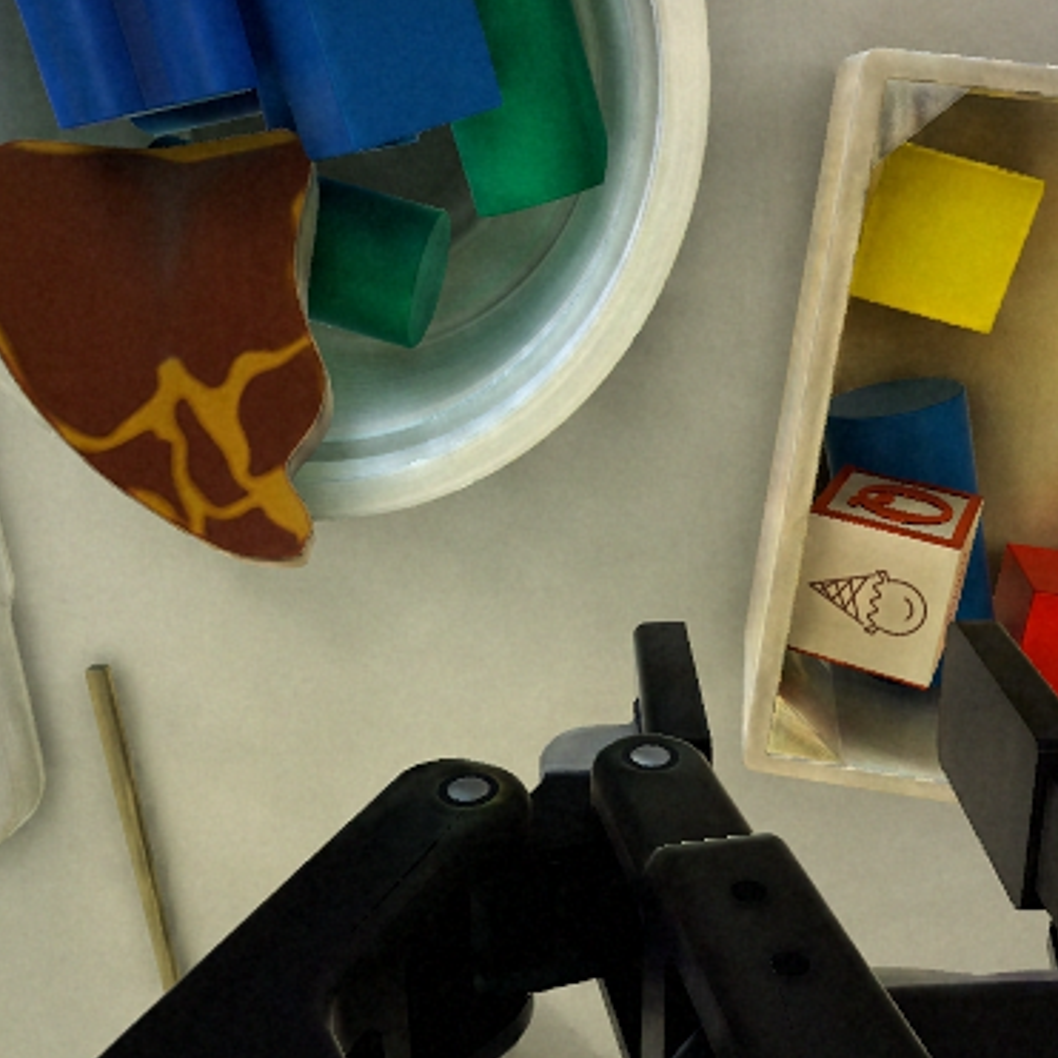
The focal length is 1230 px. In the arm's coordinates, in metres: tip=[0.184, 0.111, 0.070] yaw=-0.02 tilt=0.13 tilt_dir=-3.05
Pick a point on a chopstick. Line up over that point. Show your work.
Chopstick: at (163, 951)
Spot straight below the gripper: (794, 544)
Gap right in the picture ≈ -0.167 m
Gap up in the picture ≈ -0.150 m
Picture right, in the arm's axes = (cos(yaw), sin(yaw)) = (cos(-0.02), sin(-0.02)) = (1.000, -0.020)
Picture up, in the arm's axes = (-sin(yaw), cos(yaw)) = (0.020, 1.000)
Move = gap right × picture right + gap up × picture up = -0.167 × (1.000, -0.020) + (-0.150) × (0.020, 1.000) = (-0.170, -0.147) m
Target = tip + move = (0.184, 0.111) + (-0.170, -0.147) = (0.014, -0.036) m
Length of the move = √((-0.170)² + (-0.147)²) = 0.225 m
Lined up to begin with (within 0.02 m)? 0.225 ≥ 0.02, so no
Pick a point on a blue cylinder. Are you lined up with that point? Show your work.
Blue cylinder: at (905, 420)
Spot straight below the gripper: (794, 544)
Gap right in the picture ≈ 0.022 m
Gap up in the picture ≈ 0.015 m
Picture right, in the arm's axes = (cos(yaw), sin(yaw)) = (cos(-0.02), sin(-0.02)) = (1.000, -0.020)
Picture up, in the arm's axes = (-sin(yaw), cos(yaw)) = (0.020, 1.000)
Move = gap right × picture right + gap up × picture up = 0.022 × (1.000, -0.020) + 0.015 × (0.020, 1.000) = (0.022, 0.015) m
Target = tip + move = (0.184, 0.111) + (0.022, 0.015) = (0.206, 0.126) m
Length of the move = √(0.022² + 0.015²) = 0.027 m
Lined up (within 0.02 m)? 0.027 ≥ 0.02, so no
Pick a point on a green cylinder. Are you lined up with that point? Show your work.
Green cylinder: at (394, 295)
Spot straight below the gripper: (794, 544)
Gap right in the picture ≈ -0.079 m
Gap up in the picture ≈ 0.040 m
Picture right, in the arm's axes = (cos(yaw), sin(yaw)) = (cos(-0.02), sin(-0.02)) = (1.000, -0.020)
Picture up, in the arm's axes = (-sin(yaw), cos(yaw)) = (0.020, 1.000)
Move = gap right × picture right + gap up × picture up = -0.079 × (1.000, -0.020) + 0.040 × (0.020, 1.000) = (-0.078, 0.042) m
Target = tip + move = (0.184, 0.111) + (-0.078, 0.042) = (0.106, 0.153) m
Length of the move = √((-0.078)² + 0.042²) = 0.089 m
Lined up (within 0.02 m)? 0.089 ≥ 0.02, so no
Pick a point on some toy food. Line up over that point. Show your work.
Toy food: at (138, 375)
Spot straight below the gripper: (794, 544)
Gap right in the picture ≈ -0.118 m
Gap up in the picture ≈ 0.031 m
Picture right, in the arm's axes = (cos(yaw), sin(yaw)) = (cos(-0.02), sin(-0.02)) = (1.000, -0.020)
Picture up, in the arm's axes = (-sin(yaw), cos(yaw)) = (0.020, 1.000)
Move = gap right × picture right + gap up × picture up = -0.118 × (1.000, -0.020) + 0.031 × (0.020, 1.000) = (-0.117, 0.033) m
Target = tip + move = (0.184, 0.111) + (-0.117, 0.033) = (0.067, 0.144) m
Length of the move = √((-0.117)² + 0.033²) = 0.122 m
Lined up to begin with (within 0.02 m)? 0.122 ≥ 0.02, so no
